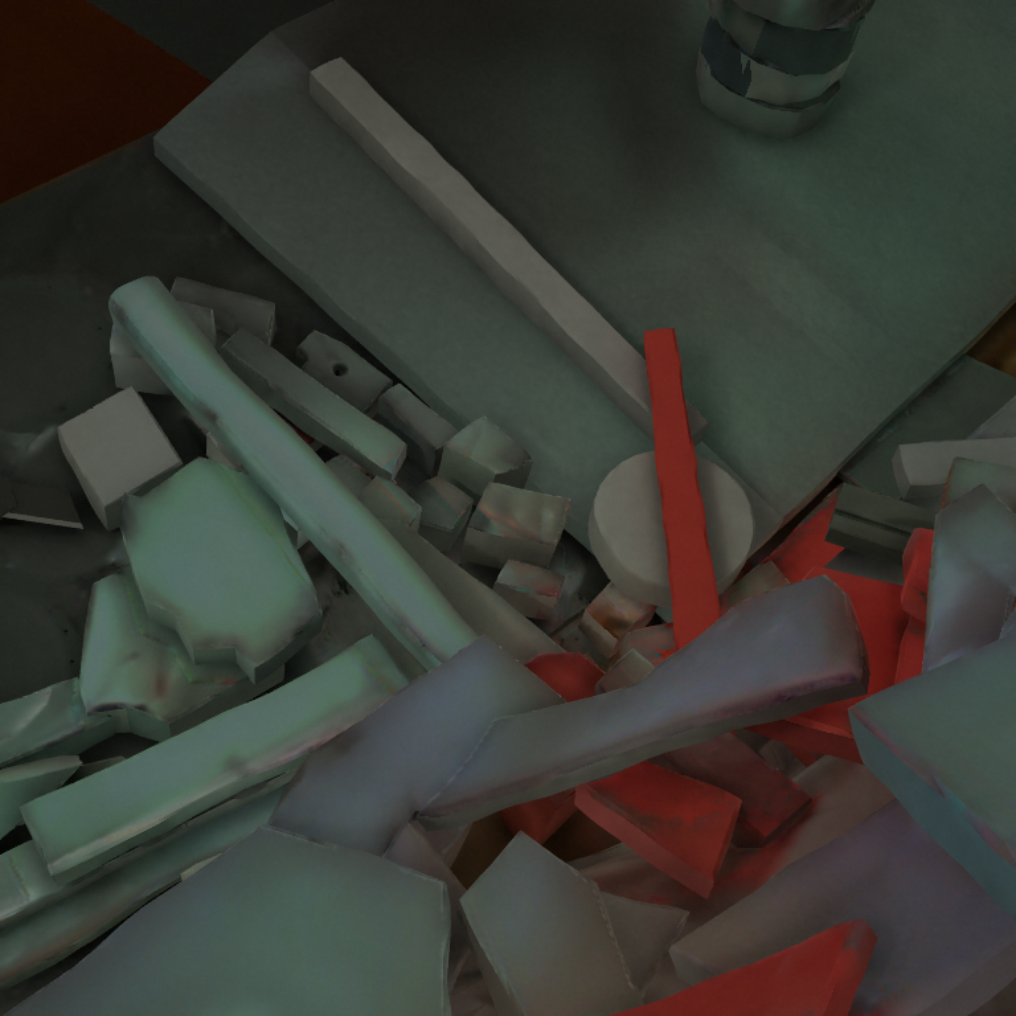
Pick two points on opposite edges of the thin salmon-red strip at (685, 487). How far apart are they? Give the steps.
True span ≈ 1.8 cm
Opposite edges: (660, 490), (699, 486)
Span in pixels = √((699 − 660)² + (490 − 486)²) = 39 px
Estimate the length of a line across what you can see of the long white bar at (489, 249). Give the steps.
True span ≈ 2.6 cm
Opposite edges: (476, 263), (514, 226)
Span in pixels = √((514 − 476)² + (263 − 226)²) = 53 px
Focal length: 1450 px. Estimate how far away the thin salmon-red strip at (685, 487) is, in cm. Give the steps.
Distance = focal length × true span / span in pixels = 1450 × 1.8 / 39 = 66.9 cm
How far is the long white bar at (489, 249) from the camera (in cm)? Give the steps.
Distance = focal length × true span / span in pixels = 1450 × 2.6 / 53 = 71.1 cm
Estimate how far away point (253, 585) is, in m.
0.603
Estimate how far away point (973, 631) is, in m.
0.423
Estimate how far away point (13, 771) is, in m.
0.566
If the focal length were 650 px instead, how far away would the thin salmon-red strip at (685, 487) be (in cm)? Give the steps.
Distance = focal length × true span / span in pixels = 650 × 1.8 / 39 = 30.0 cm
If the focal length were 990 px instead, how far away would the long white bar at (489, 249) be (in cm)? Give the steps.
Distance = focal length × true span / span in pixels = 990 × 2.6 / 53 = 48.6 cm
